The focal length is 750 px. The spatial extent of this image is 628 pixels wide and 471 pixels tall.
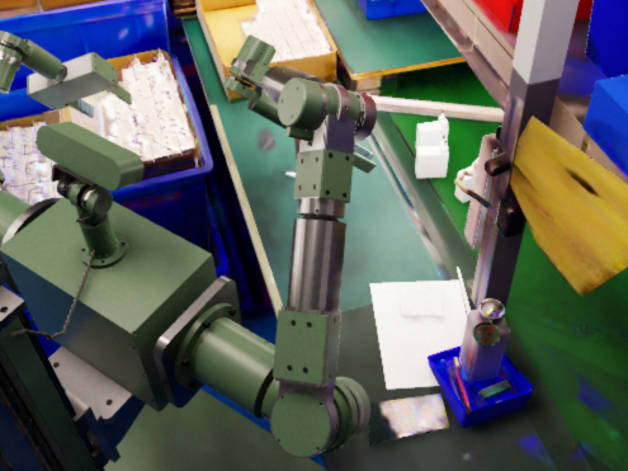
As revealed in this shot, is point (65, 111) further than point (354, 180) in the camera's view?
Yes

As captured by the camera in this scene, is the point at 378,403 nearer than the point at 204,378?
No

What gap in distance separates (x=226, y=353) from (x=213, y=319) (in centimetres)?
5.7

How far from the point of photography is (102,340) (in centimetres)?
106.7

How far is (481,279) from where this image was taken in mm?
1201

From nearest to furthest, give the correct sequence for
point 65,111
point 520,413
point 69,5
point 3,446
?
point 3,446 < point 520,413 < point 65,111 < point 69,5

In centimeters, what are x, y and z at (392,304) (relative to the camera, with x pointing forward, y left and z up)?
(126.8, -13.2, -11.4)

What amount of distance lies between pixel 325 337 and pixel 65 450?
1.440 feet

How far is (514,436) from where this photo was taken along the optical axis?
43.44 inches

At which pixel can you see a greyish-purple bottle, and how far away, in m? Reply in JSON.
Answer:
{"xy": [486, 338], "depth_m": 1.038}

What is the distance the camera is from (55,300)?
42.40 inches

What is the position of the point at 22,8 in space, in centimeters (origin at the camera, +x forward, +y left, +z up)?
(175.2, 69.1, 53.8)

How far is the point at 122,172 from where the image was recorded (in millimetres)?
918

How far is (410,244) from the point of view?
4.457 feet

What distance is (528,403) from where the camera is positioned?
3.733 ft

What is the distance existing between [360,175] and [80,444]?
0.71 m

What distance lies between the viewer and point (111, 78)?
4.663 ft

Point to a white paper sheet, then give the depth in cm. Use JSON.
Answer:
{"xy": [397, 344], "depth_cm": 121.3}

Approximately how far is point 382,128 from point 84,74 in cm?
60.7

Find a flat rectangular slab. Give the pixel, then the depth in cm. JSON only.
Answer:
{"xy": [382, 422], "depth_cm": 112.1}
